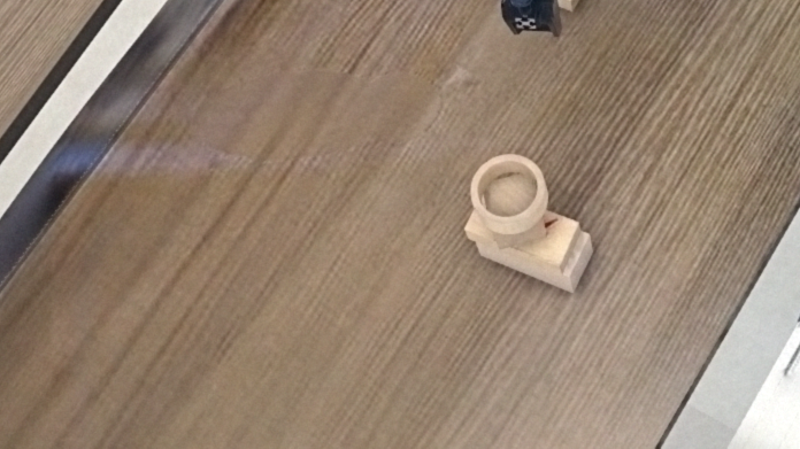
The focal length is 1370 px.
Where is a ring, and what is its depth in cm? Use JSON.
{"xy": [513, 226], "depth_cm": 74.2}
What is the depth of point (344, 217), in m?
0.863
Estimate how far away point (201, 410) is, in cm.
82.6
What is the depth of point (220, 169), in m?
0.896
